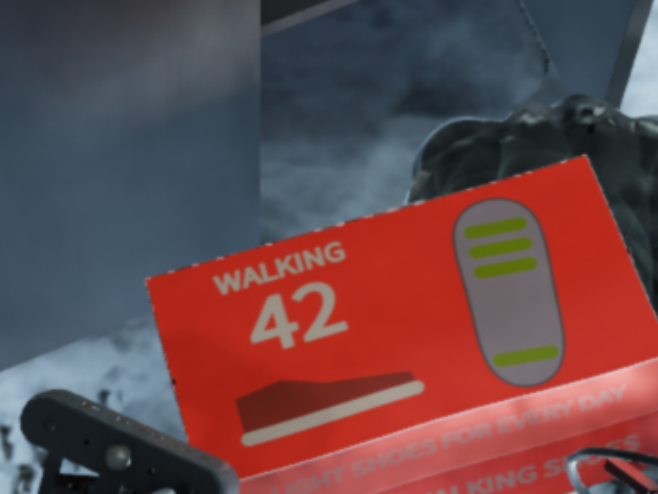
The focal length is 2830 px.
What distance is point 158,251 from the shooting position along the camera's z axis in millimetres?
2049

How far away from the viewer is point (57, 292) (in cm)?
203.8

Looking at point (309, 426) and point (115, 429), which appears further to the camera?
point (309, 426)

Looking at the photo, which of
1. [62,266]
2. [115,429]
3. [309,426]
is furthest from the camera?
[62,266]

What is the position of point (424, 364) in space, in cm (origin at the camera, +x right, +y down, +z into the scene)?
(5.7, 7.0, 168.2)

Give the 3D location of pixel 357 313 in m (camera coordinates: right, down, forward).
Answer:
(0.017, 0.040, 1.714)

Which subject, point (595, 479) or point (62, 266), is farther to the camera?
point (62, 266)

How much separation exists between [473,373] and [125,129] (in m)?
0.298

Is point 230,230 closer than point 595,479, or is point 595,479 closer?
point 595,479

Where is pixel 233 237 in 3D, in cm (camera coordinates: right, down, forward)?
(-7.0, -0.7, 209.1)

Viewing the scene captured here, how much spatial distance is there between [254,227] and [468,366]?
44.3 centimetres

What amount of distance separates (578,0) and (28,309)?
1.616ft

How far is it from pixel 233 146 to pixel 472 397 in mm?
337

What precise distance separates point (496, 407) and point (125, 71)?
308 mm

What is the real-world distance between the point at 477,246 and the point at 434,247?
0.087 feet

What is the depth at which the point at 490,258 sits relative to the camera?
172.8 centimetres

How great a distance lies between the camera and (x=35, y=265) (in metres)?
1.968

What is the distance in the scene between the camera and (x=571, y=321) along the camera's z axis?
1.688m

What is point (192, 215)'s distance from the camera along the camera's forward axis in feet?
6.595

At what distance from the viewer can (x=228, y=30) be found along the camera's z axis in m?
1.737

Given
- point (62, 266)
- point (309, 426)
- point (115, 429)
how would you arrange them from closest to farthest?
point (115, 429), point (309, 426), point (62, 266)

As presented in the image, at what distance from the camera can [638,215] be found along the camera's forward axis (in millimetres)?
2118

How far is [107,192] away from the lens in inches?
74.83
